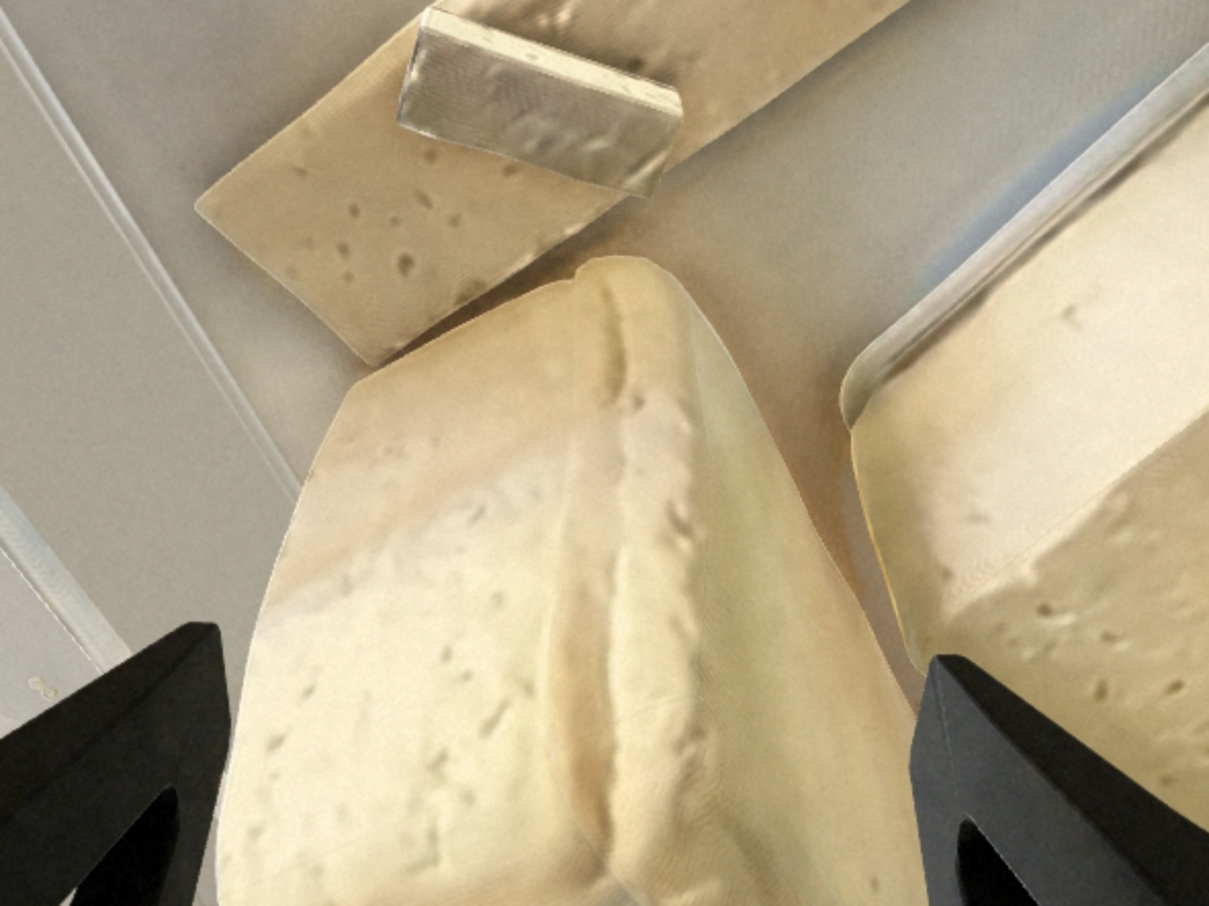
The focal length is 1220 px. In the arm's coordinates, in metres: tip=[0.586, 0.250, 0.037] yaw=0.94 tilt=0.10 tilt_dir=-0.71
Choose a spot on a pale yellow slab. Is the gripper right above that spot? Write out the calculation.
Pale yellow slab: at (624, 131)
Spot straight below the gripper: (600, 157)
Error right in the picture ≈ 0.004 m
Error up in the picture ≈ 0.005 m
Picture right, in the arm's axes = (cos(yaw), sin(yaw)) = (cos(0.94), sin(0.94)) = (0.590, 0.808)
Picture up, in the arm's axes = (-sin(yaw), cos(yaw)) = (-0.808, 0.590)
Move = error right × picture right + error up × picture up = 0.004 × (0.590, 0.808) + 0.005 × (-0.808, 0.590) = (-0.002, 0.006) m
New position = tip + move = (0.586, 0.250) + (-0.002, 0.006) = (0.584, 0.256) m
Distance to move = √((-0.002)² + 0.006²) = 0.006 m
Lined up (within 0.02 m)? 0.006 < 0.02, so yes
